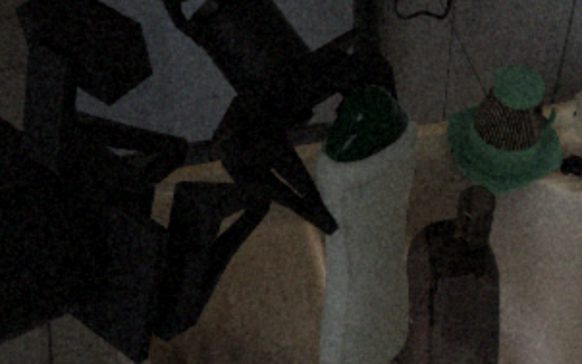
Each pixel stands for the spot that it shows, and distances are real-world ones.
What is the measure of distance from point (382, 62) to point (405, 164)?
73 mm

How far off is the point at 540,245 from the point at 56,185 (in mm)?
682

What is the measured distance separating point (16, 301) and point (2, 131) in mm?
84

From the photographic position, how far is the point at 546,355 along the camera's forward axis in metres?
1.01

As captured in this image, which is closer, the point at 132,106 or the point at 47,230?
the point at 47,230

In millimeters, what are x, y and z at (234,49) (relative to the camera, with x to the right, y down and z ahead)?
(-36, -85, 634)

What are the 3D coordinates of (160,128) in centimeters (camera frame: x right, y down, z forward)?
(-26.0, -10.8, 200.2)

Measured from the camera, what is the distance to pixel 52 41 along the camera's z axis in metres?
0.36

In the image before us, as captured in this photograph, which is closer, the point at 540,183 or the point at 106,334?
the point at 106,334

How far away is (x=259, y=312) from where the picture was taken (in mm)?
906

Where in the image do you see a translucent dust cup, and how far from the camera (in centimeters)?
(463, 291), 81.3 centimeters

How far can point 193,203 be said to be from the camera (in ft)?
1.31

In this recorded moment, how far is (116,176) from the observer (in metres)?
0.41

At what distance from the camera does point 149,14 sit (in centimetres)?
179.4

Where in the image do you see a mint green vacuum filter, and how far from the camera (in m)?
(502,133), 0.907 m

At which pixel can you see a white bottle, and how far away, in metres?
[359,155], 0.589 metres

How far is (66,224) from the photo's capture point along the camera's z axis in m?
0.38

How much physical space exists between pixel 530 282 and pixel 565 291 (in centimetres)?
3.9

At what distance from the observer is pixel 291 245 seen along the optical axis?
96.7cm

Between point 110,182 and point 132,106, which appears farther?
point 132,106
